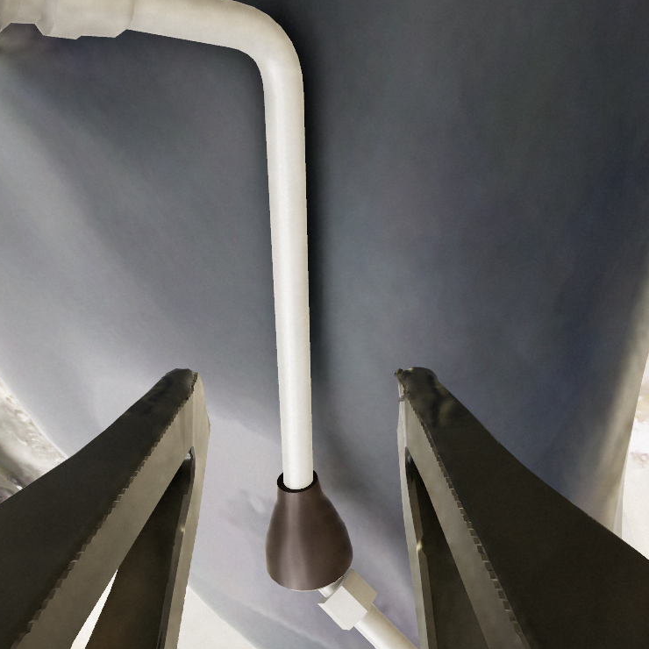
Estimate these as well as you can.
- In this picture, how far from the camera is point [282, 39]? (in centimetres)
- 14 centimetres
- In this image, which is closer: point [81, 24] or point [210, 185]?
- Point [81, 24]
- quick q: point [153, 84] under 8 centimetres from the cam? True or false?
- False
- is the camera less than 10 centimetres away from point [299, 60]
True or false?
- False
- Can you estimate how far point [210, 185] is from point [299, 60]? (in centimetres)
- 4 centimetres
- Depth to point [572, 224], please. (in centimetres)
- 17 centimetres
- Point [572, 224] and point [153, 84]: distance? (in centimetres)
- 11 centimetres
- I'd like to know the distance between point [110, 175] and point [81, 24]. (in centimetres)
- 7 centimetres
